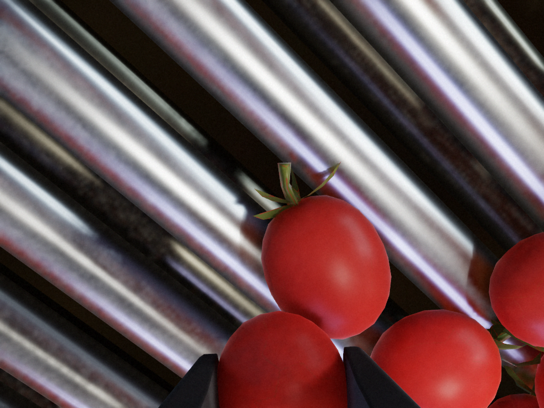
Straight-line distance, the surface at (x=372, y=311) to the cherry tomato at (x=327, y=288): 1.2 centimetres.
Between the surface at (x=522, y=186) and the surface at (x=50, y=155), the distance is 14.5 centimetres.
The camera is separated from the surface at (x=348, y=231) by 12.3 centimetres.
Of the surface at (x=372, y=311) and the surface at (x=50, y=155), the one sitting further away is the surface at (x=50, y=155).
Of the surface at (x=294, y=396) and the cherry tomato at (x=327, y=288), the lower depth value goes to the surface at (x=294, y=396).
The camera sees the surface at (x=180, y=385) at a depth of 9.6 centimetres.
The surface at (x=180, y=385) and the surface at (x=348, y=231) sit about 4.6 centimetres from each other.
